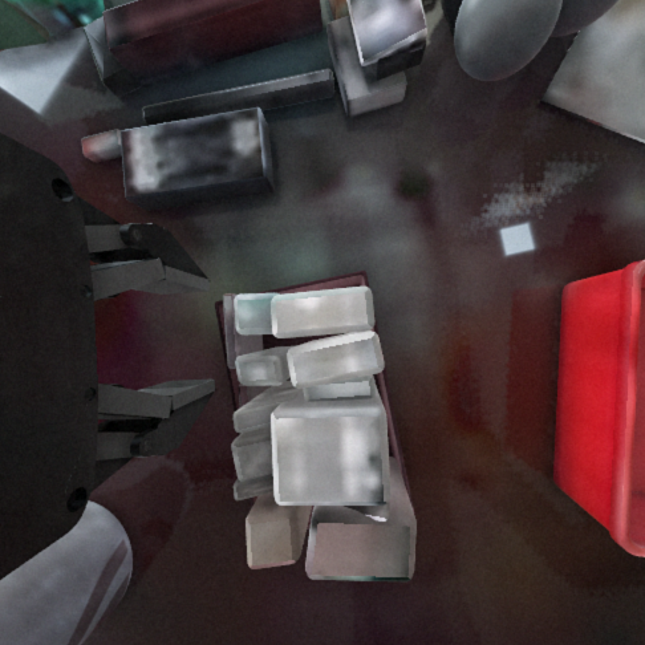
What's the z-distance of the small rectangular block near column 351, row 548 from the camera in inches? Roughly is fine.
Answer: 5 in
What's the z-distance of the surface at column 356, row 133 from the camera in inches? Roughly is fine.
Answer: 8 in
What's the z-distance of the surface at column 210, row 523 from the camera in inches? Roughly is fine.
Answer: 9 in
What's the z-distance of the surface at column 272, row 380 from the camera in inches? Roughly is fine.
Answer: 5 in
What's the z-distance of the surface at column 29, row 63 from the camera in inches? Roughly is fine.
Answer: 10 in
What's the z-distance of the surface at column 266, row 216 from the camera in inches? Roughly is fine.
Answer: 9 in
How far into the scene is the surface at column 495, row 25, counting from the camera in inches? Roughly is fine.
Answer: 6 in
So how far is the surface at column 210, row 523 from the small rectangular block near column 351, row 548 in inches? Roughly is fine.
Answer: 6 in
